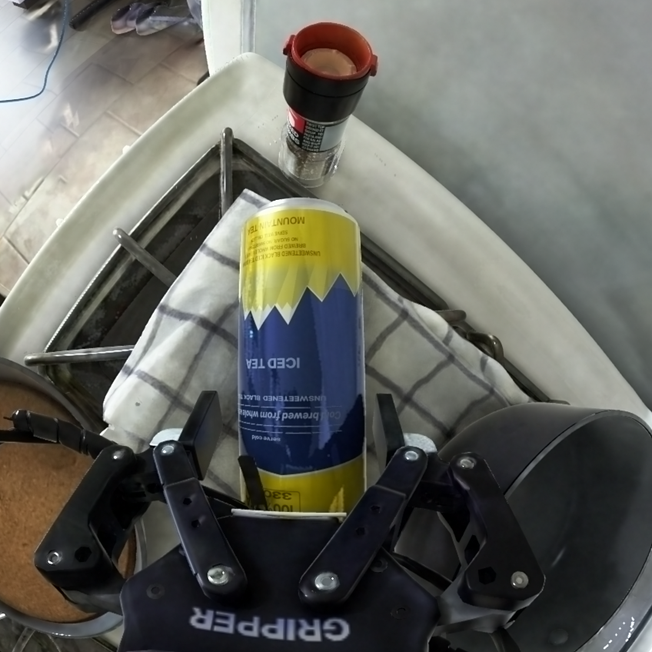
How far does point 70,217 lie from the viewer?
0.210 metres

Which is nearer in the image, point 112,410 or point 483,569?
point 483,569

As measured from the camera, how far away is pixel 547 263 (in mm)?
293

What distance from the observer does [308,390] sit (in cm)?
13.8

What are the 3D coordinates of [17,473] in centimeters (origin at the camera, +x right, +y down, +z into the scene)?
(-20.3, 10.1, 17.3)

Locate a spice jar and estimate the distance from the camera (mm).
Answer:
(325, 81), 134 mm

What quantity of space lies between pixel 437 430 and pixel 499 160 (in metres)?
0.197

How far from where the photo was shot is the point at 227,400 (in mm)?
182

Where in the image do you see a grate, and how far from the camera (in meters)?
(126, 244), 0.190 meters

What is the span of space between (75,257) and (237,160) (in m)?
0.139

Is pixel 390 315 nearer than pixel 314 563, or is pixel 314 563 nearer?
pixel 314 563

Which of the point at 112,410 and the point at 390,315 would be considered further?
the point at 390,315

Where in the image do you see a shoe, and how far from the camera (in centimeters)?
[153, 19], 108.1 centimeters

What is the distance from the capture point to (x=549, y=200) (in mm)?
234

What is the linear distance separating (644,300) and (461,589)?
0.292m

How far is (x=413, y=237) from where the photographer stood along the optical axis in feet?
0.866

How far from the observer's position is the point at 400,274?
25.6 cm

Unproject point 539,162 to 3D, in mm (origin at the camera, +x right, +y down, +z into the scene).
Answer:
(150, -112, 213)

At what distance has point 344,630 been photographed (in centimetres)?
6.6

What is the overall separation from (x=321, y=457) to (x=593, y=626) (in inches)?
8.72
